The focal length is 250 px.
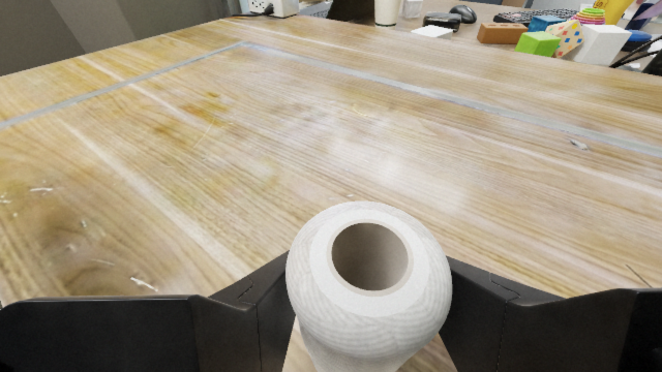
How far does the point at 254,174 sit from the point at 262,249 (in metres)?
0.091

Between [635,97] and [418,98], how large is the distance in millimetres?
311

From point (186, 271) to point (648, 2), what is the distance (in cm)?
123.6

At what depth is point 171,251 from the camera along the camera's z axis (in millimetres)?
197

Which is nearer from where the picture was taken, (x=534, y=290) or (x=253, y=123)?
(x=534, y=290)

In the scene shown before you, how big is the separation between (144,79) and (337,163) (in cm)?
39.9

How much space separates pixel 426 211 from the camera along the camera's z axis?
0.221 m

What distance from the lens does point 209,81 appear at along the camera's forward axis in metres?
0.415

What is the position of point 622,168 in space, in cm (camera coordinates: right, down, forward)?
(30.1, -1.8, 25.5)

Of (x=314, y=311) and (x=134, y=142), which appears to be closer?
(x=314, y=311)

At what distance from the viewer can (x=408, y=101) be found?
1.172 feet

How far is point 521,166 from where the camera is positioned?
259 mm

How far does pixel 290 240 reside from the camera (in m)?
0.202

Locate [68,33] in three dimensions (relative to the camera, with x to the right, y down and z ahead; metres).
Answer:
(-1.276, -0.742, 1.199)

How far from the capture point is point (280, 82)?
16.07 inches

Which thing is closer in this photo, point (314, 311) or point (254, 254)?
point (314, 311)

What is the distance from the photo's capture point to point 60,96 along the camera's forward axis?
1.259 feet
